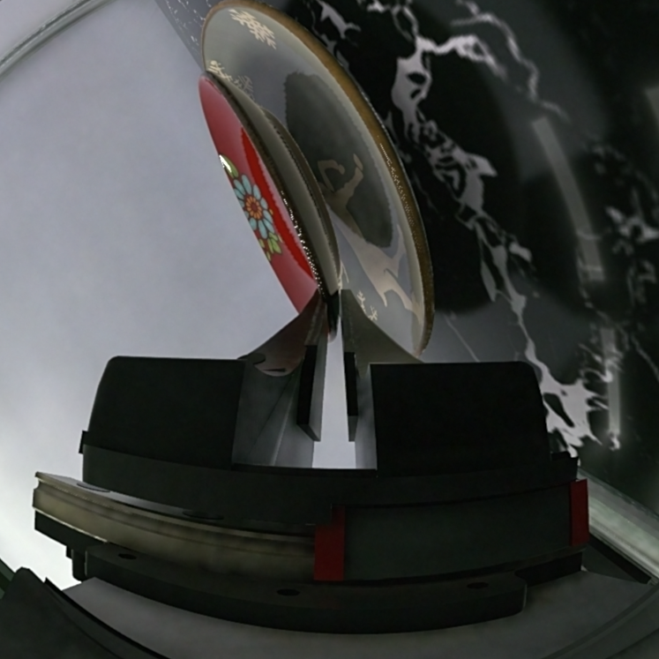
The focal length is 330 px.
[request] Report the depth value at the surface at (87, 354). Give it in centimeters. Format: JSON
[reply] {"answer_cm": 35.7}
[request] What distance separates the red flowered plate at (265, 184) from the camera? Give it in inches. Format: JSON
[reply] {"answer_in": 7.0}
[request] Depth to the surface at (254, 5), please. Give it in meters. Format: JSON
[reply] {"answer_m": 0.064}
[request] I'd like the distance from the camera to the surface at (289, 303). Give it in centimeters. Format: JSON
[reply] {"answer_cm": 41.6}
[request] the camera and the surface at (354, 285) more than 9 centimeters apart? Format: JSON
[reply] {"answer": true}
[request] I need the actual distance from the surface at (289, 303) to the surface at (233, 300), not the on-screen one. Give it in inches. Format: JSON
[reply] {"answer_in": 2.8}
